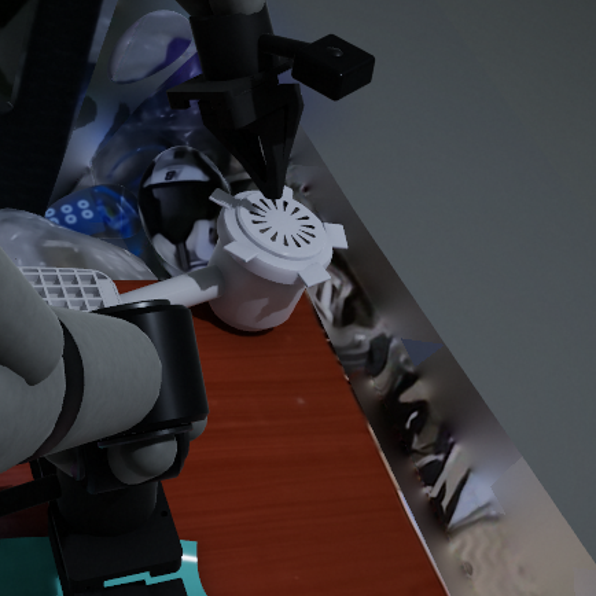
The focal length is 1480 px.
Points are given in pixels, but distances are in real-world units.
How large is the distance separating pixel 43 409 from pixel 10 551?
43.0 centimetres

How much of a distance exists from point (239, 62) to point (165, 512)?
0.342 metres

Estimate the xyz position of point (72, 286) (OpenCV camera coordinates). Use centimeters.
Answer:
(-16.2, -0.8, 106.0)

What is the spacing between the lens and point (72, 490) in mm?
811

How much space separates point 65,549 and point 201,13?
40.7 centimetres

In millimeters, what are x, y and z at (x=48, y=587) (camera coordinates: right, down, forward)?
(-153, 177, 916)

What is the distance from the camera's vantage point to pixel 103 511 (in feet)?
2.669

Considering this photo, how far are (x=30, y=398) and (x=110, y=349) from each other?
4.13 inches

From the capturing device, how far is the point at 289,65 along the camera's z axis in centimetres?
105.1

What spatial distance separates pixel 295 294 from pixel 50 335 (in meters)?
0.647

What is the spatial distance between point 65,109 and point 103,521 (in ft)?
2.645

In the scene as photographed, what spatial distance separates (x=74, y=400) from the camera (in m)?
0.549

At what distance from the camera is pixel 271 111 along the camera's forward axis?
1.040m

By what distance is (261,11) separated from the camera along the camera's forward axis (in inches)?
40.63

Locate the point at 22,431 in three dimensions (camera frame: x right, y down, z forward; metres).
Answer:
(-0.092, 0.045, 0.496)

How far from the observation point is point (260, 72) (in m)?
1.038

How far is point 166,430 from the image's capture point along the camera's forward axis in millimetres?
691

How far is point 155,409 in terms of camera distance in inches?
26.79
